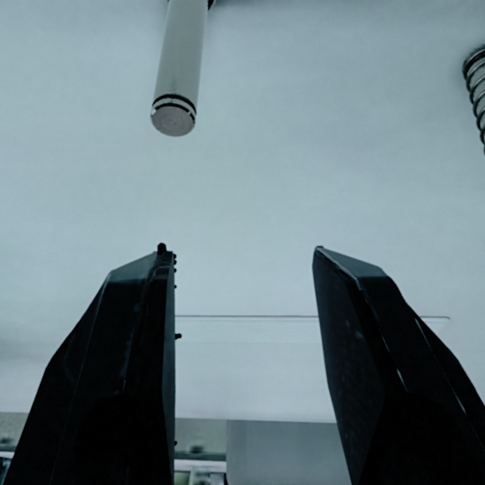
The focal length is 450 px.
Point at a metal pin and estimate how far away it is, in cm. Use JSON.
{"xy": [176, 81], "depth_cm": 11.6}
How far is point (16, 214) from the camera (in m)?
0.272
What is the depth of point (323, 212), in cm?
25.4
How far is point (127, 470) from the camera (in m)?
0.060
